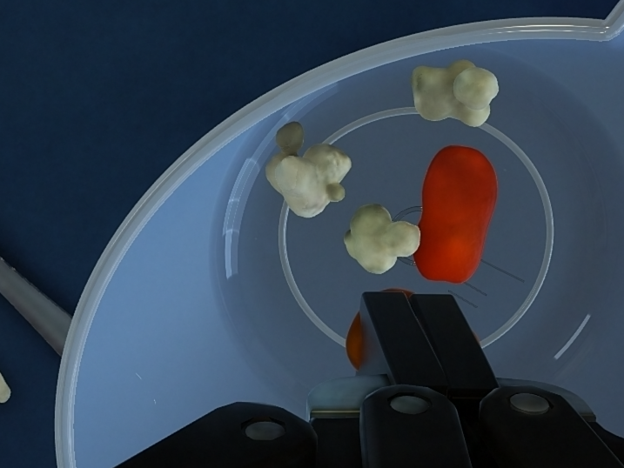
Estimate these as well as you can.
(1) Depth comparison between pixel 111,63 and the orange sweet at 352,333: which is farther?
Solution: For pixel 111,63 versus the orange sweet at 352,333, the deeper object is pixel 111,63.
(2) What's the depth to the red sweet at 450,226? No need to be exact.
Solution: The depth of the red sweet at 450,226 is 0.26 metres.
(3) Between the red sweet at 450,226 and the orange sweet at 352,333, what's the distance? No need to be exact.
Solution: The 3D distance between the red sweet at 450,226 and the orange sweet at 352,333 comes to 0.10 metres.
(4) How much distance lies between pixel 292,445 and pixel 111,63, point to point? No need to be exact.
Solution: The 3D distance between pixel 292,445 and pixel 111,63 comes to 0.16 metres.
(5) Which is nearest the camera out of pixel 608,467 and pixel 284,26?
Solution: Looking at pixel 608,467 and pixel 284,26, what sits nearer the lens is pixel 608,467.
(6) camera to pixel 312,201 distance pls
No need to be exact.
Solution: From the lens, pixel 312,201 is about 0.25 metres away.
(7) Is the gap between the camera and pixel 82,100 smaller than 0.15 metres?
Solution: No
